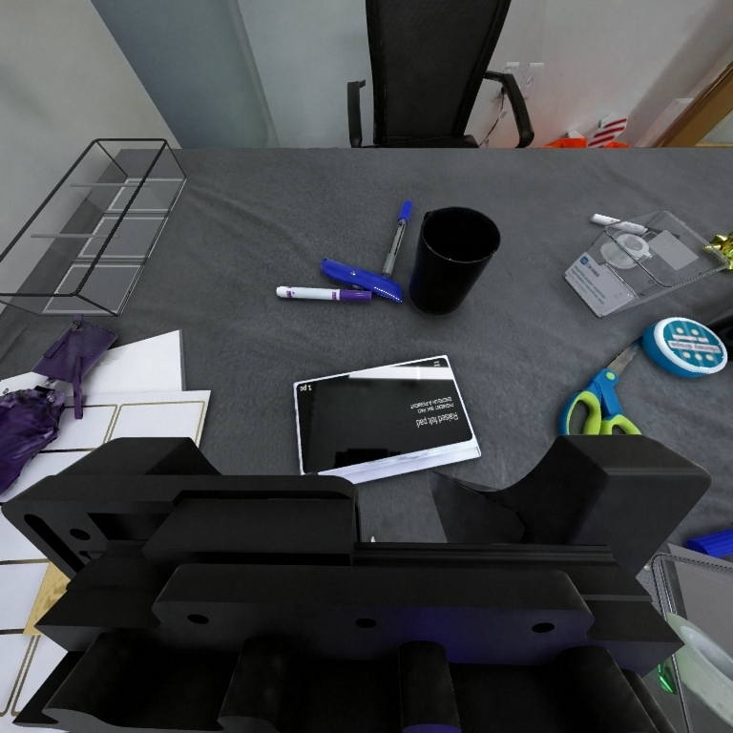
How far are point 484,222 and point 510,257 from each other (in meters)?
0.152

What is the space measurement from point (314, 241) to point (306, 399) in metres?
0.273

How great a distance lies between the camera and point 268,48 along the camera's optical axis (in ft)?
3.514

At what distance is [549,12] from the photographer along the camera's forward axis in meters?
0.971

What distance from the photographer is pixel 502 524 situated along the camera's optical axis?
0.069 metres

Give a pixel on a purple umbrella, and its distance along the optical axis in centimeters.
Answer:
[39,416], 24.3 centimeters

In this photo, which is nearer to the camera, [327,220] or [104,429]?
[104,429]

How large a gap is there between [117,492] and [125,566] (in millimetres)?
11

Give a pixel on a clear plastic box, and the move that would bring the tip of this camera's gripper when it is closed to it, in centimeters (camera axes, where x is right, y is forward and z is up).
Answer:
(671, 256), offset (38.8, 14.0, 21.6)

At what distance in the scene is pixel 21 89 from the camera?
1.126 feet

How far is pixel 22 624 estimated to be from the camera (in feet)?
0.661

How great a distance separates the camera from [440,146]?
36.35 inches

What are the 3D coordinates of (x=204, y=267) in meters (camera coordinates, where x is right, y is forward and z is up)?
(-0.258, 0.359, 0.158)

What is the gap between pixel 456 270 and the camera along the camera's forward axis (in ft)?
0.755

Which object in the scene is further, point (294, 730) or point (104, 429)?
point (104, 429)

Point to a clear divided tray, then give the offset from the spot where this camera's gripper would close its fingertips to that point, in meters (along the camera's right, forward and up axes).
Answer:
(79,244), offset (-0.428, 0.181, 0.253)

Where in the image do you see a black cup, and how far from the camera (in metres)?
(441, 262), 0.229 metres

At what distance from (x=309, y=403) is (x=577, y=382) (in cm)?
33.7

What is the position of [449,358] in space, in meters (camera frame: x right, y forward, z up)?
(0.109, 0.296, 0.011)

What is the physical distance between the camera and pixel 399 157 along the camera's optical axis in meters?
0.460

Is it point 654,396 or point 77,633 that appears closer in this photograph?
point 77,633
